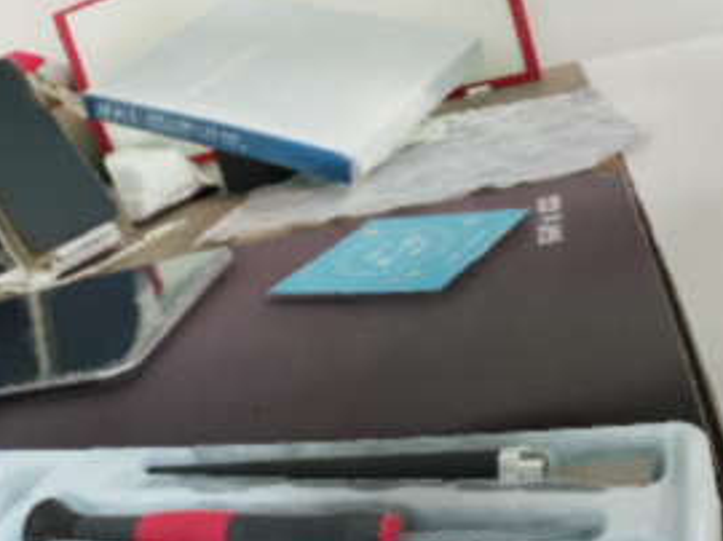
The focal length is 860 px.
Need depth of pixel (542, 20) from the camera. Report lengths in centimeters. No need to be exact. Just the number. 79
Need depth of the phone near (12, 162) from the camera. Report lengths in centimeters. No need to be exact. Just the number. 54
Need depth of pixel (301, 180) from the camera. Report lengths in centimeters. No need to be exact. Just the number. 59
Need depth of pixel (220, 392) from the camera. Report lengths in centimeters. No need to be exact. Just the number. 29
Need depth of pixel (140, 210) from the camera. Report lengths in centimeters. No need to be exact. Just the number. 62
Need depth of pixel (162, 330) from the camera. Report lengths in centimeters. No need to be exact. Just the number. 36
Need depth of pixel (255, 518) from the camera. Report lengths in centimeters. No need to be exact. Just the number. 18
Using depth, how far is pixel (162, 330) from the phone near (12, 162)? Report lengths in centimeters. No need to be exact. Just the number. 25
